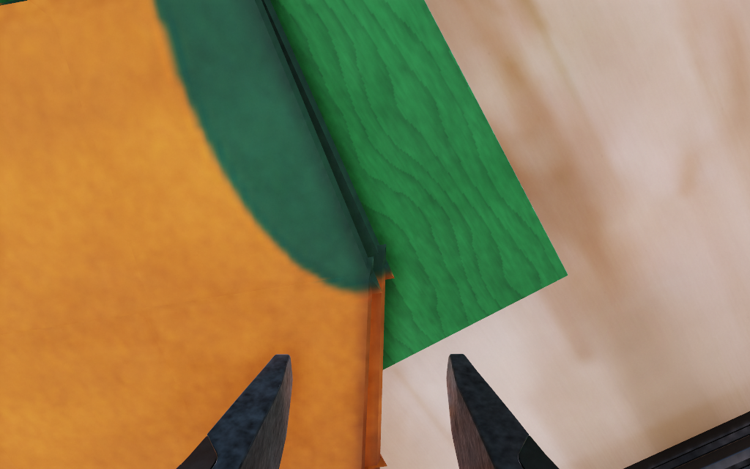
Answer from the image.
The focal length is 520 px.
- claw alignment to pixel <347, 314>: left by 7 mm, up by 7 mm
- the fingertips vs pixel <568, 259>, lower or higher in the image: lower
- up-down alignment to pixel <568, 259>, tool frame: down by 29 mm
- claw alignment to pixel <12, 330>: left by 110 mm, up by 3 mm
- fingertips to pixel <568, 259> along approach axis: 102 mm
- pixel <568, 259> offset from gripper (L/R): right by 95 mm
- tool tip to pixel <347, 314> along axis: 15 mm
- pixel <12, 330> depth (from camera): 160 mm
